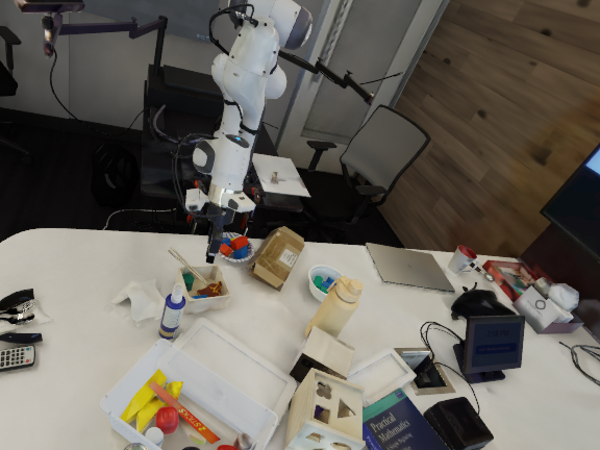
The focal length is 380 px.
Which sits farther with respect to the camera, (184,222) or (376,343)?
(184,222)

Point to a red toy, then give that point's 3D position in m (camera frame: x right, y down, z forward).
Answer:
(164, 418), at (-0.293, 0.415, 0.800)

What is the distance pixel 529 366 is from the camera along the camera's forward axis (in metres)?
1.48

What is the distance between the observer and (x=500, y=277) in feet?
6.07

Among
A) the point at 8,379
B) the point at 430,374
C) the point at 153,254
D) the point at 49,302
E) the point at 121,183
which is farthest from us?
the point at 121,183

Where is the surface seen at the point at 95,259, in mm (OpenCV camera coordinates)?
(-627, 107, 1120)

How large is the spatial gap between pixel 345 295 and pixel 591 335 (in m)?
1.38

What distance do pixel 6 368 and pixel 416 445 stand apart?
3.228 ft

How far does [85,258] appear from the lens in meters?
1.11

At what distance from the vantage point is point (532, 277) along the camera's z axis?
1.97m

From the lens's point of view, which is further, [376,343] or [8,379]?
[376,343]

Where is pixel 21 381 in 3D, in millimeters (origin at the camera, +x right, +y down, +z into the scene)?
(-616, 347, 793)

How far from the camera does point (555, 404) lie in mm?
1374

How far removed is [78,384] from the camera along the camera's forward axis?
0.83 m

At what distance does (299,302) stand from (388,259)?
530mm

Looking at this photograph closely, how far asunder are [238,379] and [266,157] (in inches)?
39.46

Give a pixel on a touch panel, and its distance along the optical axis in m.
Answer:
(499, 343), 1.320 m

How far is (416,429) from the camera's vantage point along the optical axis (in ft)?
3.39

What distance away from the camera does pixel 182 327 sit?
1.05 metres

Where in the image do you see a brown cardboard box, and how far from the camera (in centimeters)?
[277, 244], 140.9 centimeters
